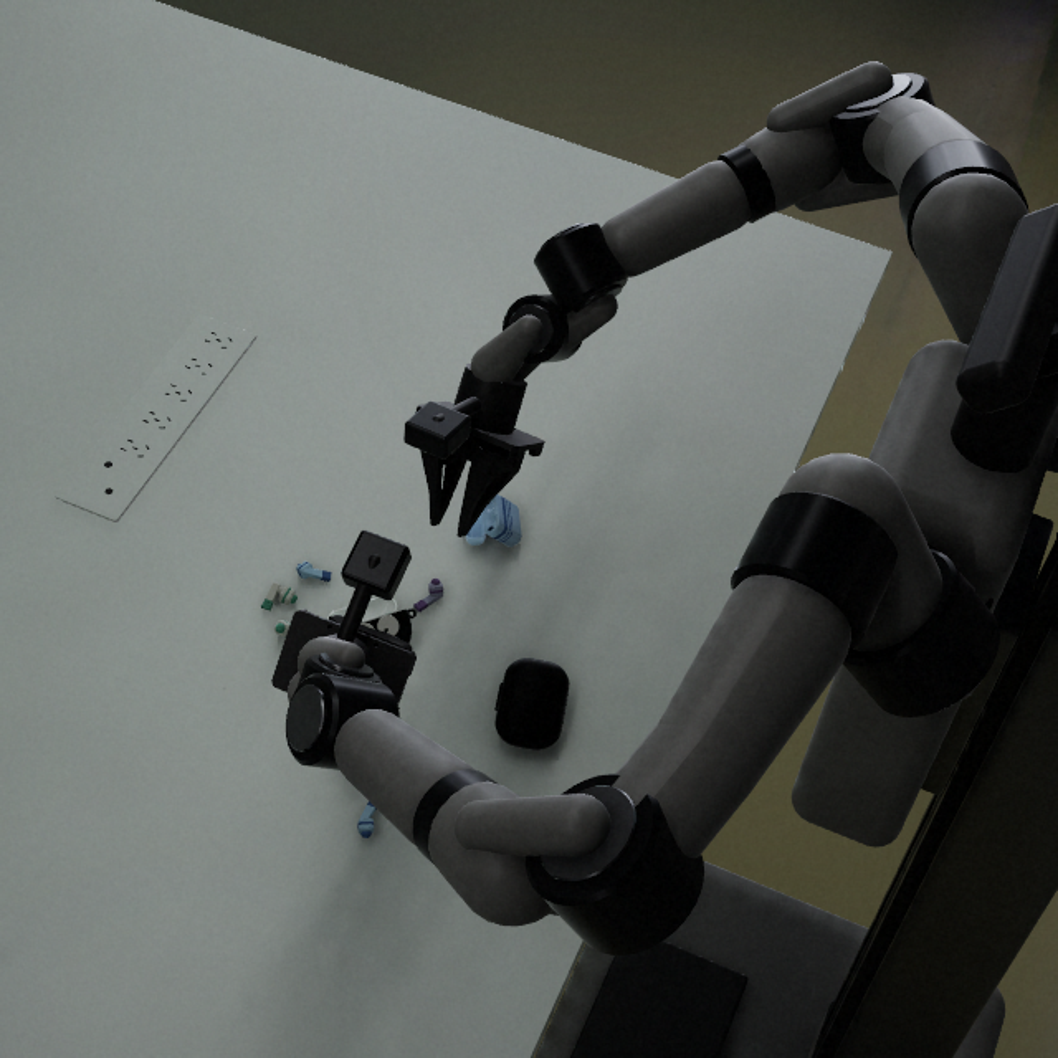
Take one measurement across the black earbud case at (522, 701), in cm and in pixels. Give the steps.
Physical size ≈ 6.1 cm
Edge pixels: (497, 697), (565, 710)
Size in pixels = √((565 - 497)² + (710 - 697)²) = 69 px
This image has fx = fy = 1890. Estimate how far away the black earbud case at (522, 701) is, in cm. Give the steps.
Depth = focal length × physical size / size in pixels = 1890 × 6.1 / 69 = 167.1 cm
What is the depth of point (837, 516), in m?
1.140
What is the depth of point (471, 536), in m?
1.817
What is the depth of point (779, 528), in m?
1.147
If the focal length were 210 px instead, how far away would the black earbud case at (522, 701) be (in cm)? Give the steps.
Depth = focal length × physical size / size in pixels = 210 × 6.1 / 69 = 18.6 cm
